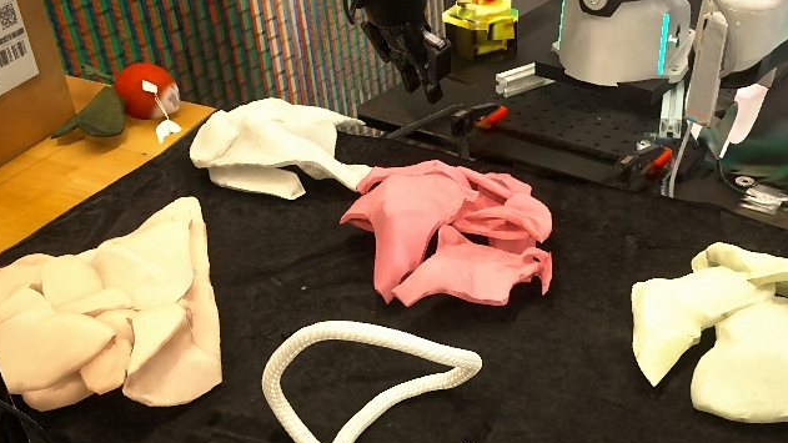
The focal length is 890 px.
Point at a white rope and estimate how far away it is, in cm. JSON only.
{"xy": [455, 356], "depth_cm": 61.4}
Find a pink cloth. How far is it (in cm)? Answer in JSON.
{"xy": [525, 221], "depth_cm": 79.9}
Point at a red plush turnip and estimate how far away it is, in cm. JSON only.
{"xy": [142, 100], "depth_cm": 110.2}
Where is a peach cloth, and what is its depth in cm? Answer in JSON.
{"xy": [50, 317], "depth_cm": 69.2}
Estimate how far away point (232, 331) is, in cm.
76.9
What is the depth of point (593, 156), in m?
1.061
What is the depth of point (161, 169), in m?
1.021
